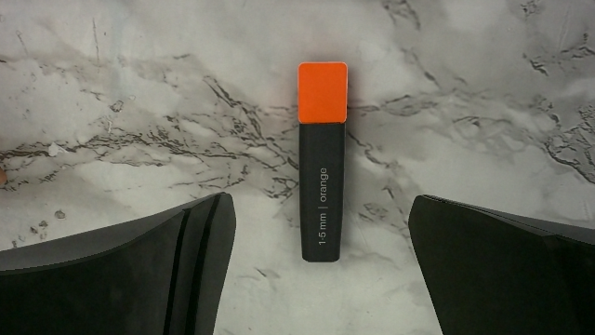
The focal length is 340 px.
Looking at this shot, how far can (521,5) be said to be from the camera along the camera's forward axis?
16.9 cm

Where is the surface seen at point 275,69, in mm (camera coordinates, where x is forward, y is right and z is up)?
(177, -11, 51)

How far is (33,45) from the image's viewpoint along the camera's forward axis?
17.6cm

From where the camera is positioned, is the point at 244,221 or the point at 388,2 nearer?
the point at 388,2

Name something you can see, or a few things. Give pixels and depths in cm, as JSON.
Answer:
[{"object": "black highlighter", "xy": [328, 187], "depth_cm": 17.4}]

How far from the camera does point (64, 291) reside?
3.3 centimetres

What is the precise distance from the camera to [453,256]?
0.269ft

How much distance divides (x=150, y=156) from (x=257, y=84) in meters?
0.071

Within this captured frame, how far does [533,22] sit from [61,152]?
0.838ft

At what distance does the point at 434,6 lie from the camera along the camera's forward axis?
0.558ft

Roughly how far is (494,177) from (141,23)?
20.3 centimetres

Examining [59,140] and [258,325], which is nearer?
[59,140]

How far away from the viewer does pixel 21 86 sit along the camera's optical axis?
7.10 inches

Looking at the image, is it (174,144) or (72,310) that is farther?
(174,144)

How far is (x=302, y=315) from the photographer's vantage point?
0.678 ft

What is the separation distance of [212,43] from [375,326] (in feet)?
0.611

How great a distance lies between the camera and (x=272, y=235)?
0.196m

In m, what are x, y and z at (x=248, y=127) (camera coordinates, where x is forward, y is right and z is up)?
(0.184, -0.026, 0.021)
